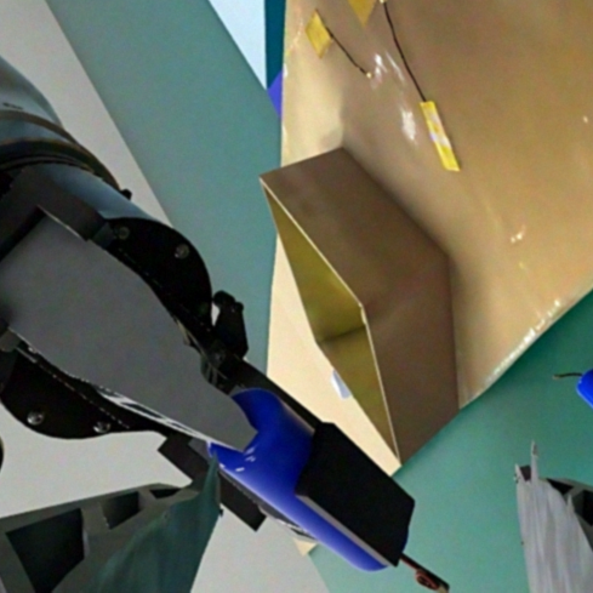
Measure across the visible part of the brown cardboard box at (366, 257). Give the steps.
Real size ≈ 22.8 cm
Edges: (330, 150), (429, 440)
Apparent size = √((429 − 330)² + (440 − 150)²) = 306 px
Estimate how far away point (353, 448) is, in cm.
20.6
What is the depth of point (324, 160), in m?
0.689
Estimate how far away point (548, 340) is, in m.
0.587
